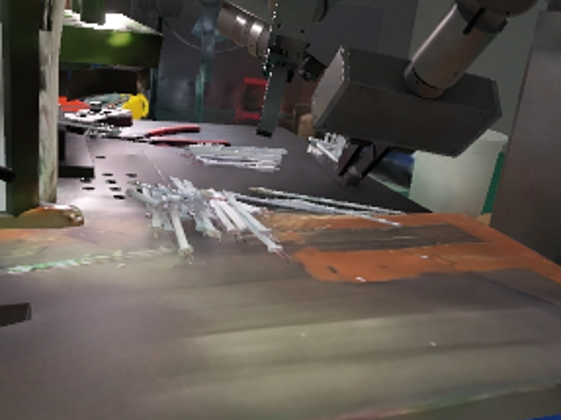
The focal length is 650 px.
The camera is separated from the spot at pixel [174, 221] by 513 mm.
For the spot at pixel [499, 6] versus the red handled pliers at [180, 129], the deeper object is the red handled pliers at [180, 129].
The 3D distance between the red handled pliers at [180, 129] and the spot at pixel [554, 73] comes to 594 mm.
The real-world distance between the spot at pixel [163, 229] and the spot at pixel [225, 165] is approximately 296 mm.
The photo places the spot at pixel [225, 165] at a depth of 777 mm.
